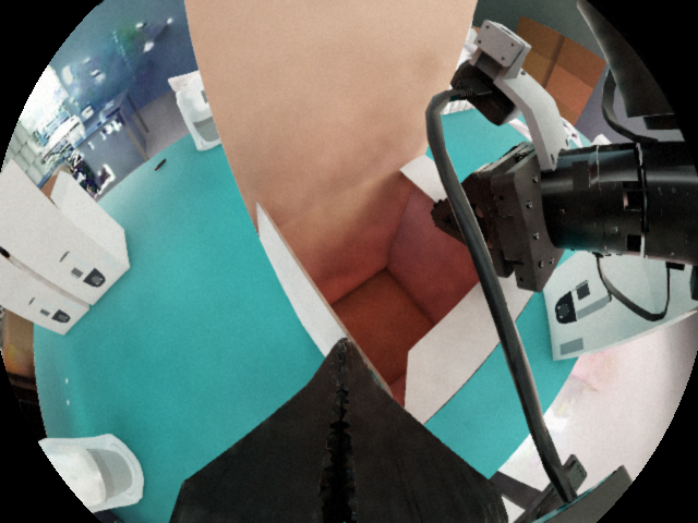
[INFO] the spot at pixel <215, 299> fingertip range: 0.376 meters
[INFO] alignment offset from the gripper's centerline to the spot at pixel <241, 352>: 0.166 meters to the left; 0.196 meters down
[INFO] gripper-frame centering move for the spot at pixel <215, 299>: 0.231 meters to the left; 0.141 meters down
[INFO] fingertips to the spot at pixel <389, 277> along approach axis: 0.283 meters
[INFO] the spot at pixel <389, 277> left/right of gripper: right
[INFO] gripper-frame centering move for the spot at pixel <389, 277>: 0.068 meters to the right; 0.107 meters down
